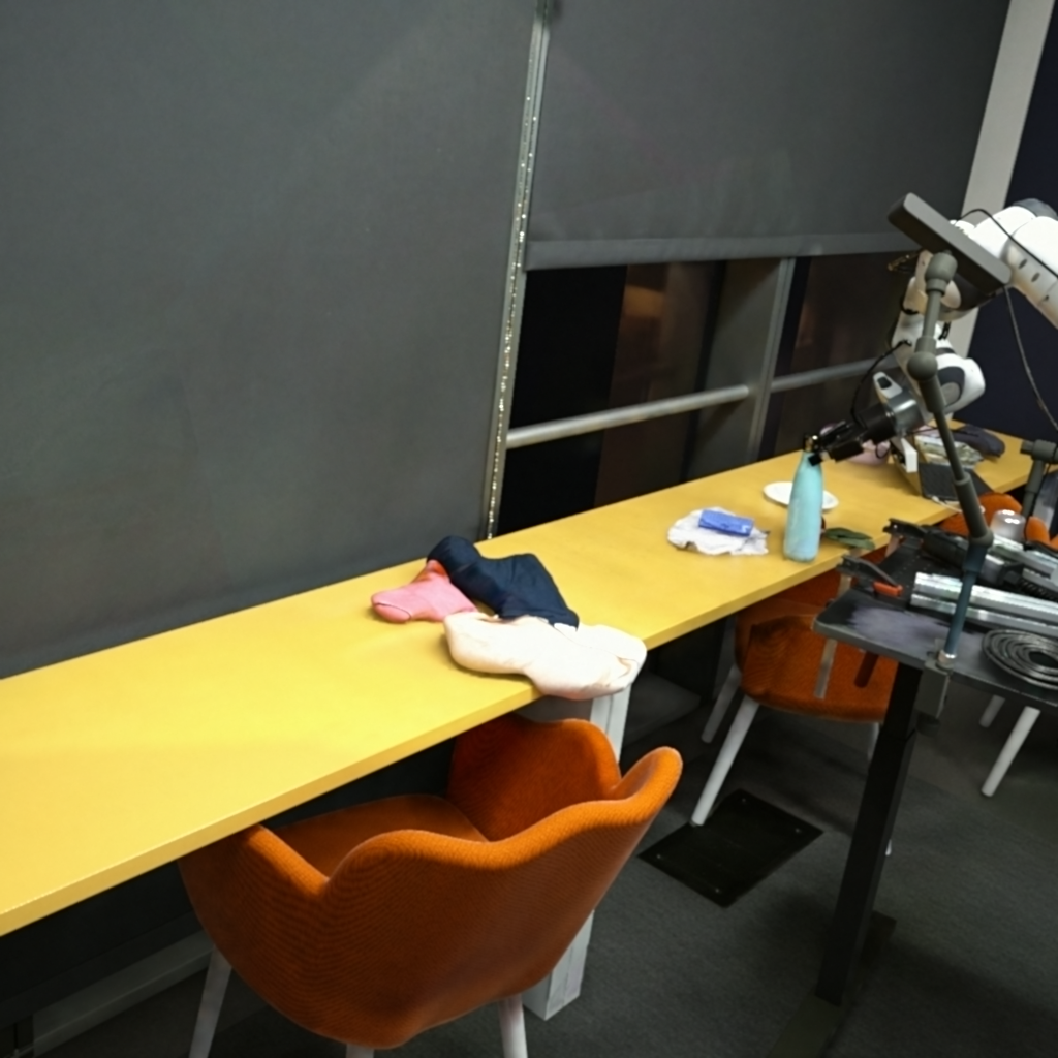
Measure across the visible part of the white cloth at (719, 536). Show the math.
Real size ≈ 20.1 cm
Edges: (674, 523), (767, 551)
Size in the image = √((767 - 674)² + (551 - 523)²) = 97 px
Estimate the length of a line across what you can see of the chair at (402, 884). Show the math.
Real size ≈ 59.3 cm
Edges: (185, 884), (610, 884)
Size in the image = 610 - 185 = 425 px
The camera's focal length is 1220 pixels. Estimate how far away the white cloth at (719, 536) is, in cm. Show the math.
Distance from the camera = focal length · real size / size in the image = 1220 · 20.1 / 97 = 252.8 cm
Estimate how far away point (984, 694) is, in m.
3.735
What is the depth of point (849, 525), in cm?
274.8
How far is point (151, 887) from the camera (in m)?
2.100
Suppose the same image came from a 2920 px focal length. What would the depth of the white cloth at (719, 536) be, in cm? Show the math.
Distance from the camera = focal length · real size / size in the image = 2920 · 20.1 / 97 = 605.1 cm
